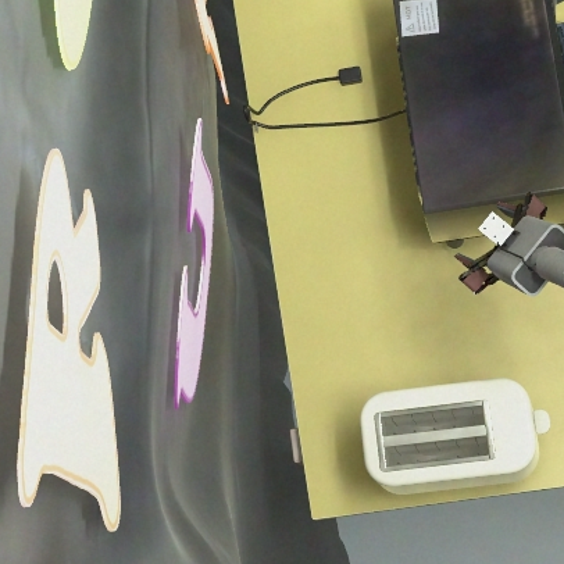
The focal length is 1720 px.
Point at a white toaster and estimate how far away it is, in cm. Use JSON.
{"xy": [481, 418], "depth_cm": 239.8}
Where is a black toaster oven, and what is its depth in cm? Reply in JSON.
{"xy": [491, 32], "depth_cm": 238.6}
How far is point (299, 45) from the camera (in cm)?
264.3
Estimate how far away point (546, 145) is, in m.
2.34
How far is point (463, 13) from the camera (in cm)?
239.8
